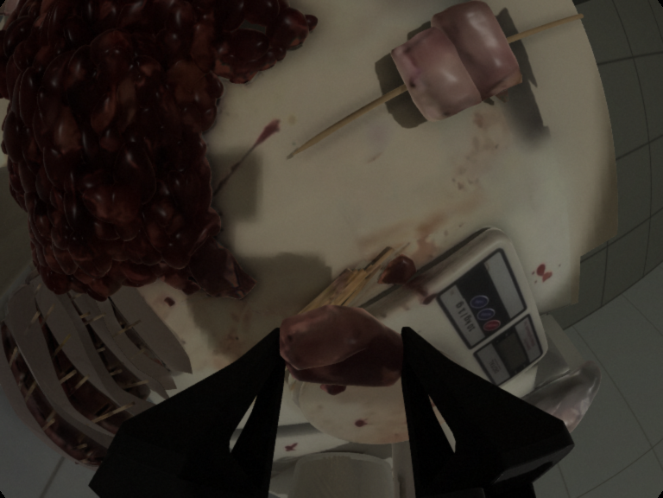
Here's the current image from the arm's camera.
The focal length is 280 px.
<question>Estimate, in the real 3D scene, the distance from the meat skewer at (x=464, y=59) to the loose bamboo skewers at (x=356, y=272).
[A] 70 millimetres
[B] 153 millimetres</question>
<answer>[B] 153 millimetres</answer>
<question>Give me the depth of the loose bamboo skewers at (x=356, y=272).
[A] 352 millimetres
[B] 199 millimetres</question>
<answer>[B] 199 millimetres</answer>
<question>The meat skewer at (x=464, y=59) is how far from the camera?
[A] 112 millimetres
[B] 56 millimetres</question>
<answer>[A] 112 millimetres</answer>
